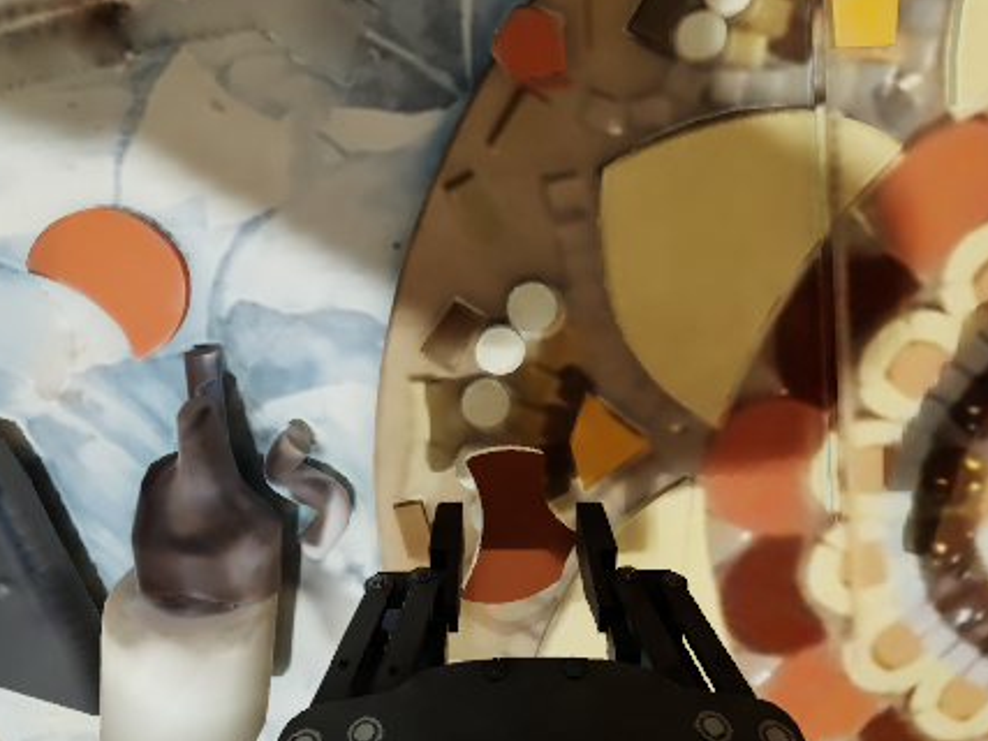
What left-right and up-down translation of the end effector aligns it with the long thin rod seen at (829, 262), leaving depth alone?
Right 9.3 centimeters, then up 6.9 centimeters.
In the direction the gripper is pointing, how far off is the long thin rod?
3.3 centimeters.
